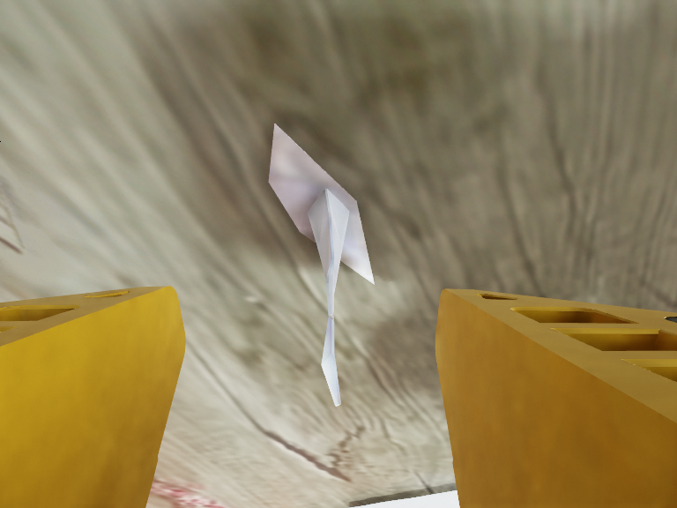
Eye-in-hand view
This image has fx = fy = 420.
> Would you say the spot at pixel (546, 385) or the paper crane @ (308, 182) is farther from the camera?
paper crane @ (308, 182)
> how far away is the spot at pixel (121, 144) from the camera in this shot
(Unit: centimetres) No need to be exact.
12
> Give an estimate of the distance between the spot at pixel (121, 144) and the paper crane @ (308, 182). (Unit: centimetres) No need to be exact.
5
